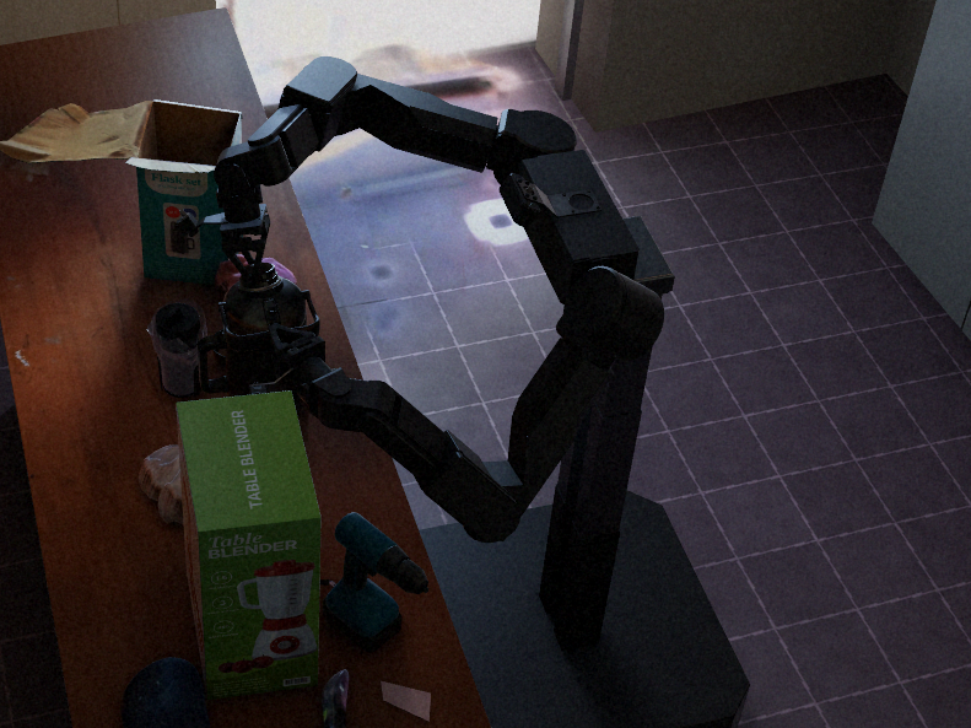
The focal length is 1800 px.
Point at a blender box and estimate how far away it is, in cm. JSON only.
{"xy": [257, 626], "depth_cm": 251.5}
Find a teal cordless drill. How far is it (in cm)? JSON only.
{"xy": [379, 614], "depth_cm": 267.8}
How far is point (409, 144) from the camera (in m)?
3.03
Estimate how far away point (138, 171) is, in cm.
308.2
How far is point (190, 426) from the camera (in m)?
2.48
